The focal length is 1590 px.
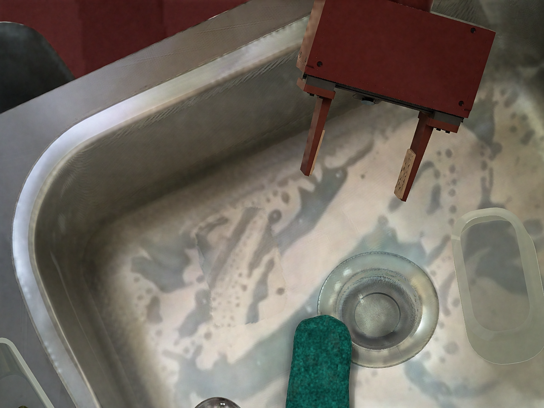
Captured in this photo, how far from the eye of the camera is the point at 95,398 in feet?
4.575

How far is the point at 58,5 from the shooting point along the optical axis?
2.219 metres

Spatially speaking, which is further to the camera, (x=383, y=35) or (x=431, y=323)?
(x=431, y=323)

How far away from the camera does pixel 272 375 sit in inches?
63.60

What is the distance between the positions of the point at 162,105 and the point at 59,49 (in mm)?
783

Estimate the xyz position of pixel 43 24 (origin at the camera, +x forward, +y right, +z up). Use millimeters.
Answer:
(2213, -319, 250)

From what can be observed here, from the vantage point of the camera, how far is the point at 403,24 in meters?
1.261

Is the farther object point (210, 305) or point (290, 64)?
point (210, 305)

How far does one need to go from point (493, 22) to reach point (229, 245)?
354 mm

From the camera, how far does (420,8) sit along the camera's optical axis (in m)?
1.264

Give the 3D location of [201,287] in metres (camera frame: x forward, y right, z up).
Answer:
(1.639, -0.073, -0.086)

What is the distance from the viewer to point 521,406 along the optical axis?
5.213ft

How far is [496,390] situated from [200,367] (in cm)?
29.9

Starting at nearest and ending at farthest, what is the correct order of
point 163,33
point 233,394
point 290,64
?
1. point 290,64
2. point 233,394
3. point 163,33

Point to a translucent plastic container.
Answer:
(490, 287)

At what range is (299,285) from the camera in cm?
163.9

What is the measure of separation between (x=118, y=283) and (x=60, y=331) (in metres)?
0.230

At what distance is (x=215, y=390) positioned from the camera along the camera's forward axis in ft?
5.285
